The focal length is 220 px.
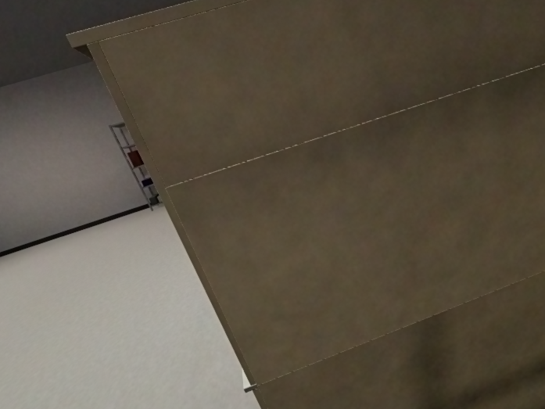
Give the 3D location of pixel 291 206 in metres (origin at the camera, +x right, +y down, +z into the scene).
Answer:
(0.019, 0.002, 0.239)

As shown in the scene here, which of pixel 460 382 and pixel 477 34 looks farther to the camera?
pixel 460 382

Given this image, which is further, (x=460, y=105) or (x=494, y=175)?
(x=494, y=175)

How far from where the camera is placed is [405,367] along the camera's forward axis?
36.5cm

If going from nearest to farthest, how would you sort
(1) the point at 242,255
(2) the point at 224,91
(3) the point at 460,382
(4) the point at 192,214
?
(2) the point at 224,91
(4) the point at 192,214
(1) the point at 242,255
(3) the point at 460,382

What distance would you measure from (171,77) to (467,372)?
2.064 ft

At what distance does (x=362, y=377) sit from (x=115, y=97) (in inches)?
18.91

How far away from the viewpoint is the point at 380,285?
30.0 centimetres

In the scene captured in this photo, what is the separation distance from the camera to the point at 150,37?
173 millimetres

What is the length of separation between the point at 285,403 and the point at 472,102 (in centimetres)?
46.2

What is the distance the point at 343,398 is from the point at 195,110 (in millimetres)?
461

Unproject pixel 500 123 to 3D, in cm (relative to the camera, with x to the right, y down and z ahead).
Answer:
(25.8, -9.2, 26.5)

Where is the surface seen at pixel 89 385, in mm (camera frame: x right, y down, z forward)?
(-998, 980, 1147)

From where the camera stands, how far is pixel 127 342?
1362 millimetres

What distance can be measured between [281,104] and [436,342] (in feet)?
1.403

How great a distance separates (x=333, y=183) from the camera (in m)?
0.242

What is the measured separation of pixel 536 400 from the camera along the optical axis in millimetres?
489

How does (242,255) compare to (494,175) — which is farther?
(494,175)

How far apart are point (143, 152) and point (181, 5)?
0.121 meters

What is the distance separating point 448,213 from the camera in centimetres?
28.9

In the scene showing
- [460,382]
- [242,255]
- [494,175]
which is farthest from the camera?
[460,382]

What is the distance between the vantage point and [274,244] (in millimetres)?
249

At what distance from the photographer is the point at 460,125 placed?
255 mm
